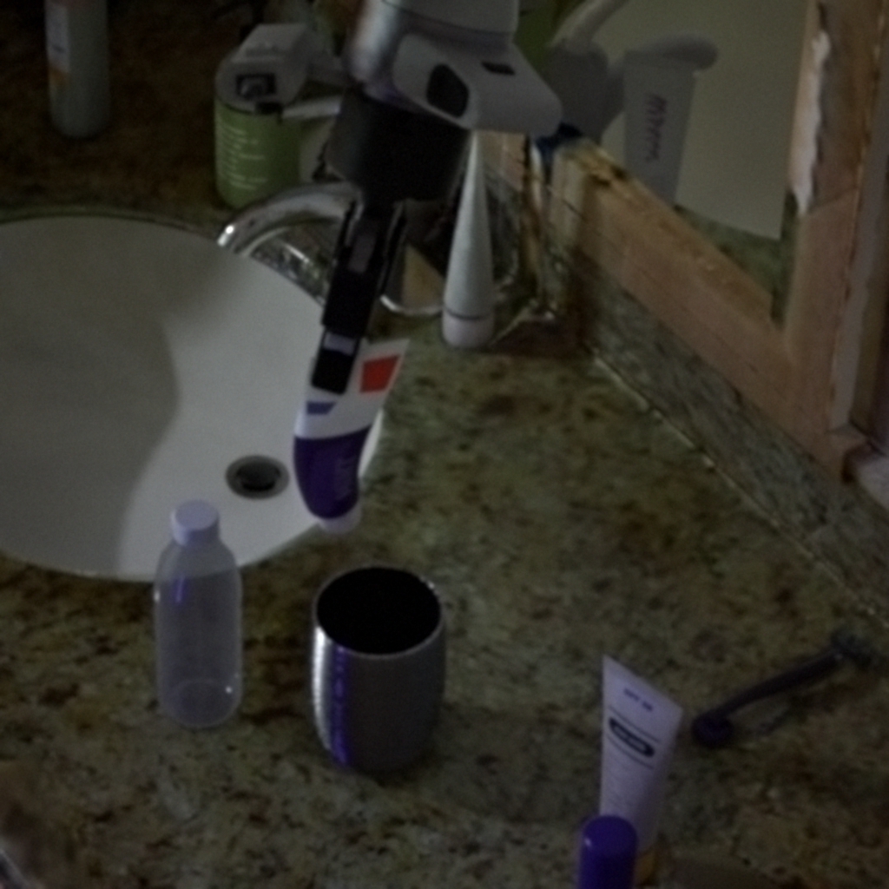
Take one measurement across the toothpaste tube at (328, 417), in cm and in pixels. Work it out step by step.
Actual size ≈ 4.3 cm
Edge pixels: (299, 408), (370, 430)
Size in the image = √((370 - 299)² + (430 - 408)²) = 74 px
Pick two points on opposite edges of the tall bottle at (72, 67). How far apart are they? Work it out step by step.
Actual size ≈ 4.3 cm
Edge pixels: (49, 69), (108, 66)
Size in the image = √((108 - 49)² + (69 - 66)²) = 59 px
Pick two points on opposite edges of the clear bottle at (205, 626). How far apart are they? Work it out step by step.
Actual size ≈ 5.3 cm
Edge pixels: (153, 628), (242, 626)
Size in the image = √((242 - 153)² + (628 - 626)²) = 89 px
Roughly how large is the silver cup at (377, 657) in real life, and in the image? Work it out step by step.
Actual size ≈ 12.5 cm
Edge pixels: (377, 563), (377, 771)
Size in the image = 771 - 563 = 208 px
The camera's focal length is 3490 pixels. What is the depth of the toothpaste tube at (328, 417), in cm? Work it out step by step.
Distance from the camera = focal length · actual size / size in the image = 3490 · 4.3 / 74 = 202.8 cm
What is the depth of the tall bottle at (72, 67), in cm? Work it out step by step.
Distance from the camera = focal length · actual size / size in the image = 3490 · 4.3 / 59 = 254.4 cm
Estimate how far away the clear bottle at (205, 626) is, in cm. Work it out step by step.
Distance from the camera = focal length · actual size / size in the image = 3490 · 5.3 / 89 = 207.8 cm
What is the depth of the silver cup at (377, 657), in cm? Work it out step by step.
Distance from the camera = focal length · actual size / size in the image = 3490 · 12.5 / 208 = 209.7 cm
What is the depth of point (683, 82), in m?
2.211
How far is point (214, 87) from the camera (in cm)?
261.5
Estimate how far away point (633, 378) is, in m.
2.375
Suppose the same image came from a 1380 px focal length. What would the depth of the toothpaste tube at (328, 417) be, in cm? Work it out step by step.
Distance from the camera = focal length · actual size / size in the image = 1380 · 4.3 / 74 = 80.2 cm
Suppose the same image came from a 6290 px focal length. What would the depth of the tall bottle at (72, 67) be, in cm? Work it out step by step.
Distance from the camera = focal length · actual size / size in the image = 6290 · 4.3 / 59 = 458.4 cm
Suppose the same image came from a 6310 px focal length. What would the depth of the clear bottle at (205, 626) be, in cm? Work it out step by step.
Distance from the camera = focal length · actual size / size in the image = 6310 · 5.3 / 89 = 375.8 cm
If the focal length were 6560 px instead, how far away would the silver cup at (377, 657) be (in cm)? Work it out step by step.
Distance from the camera = focal length · actual size / size in the image = 6560 · 12.5 / 208 = 394.2 cm
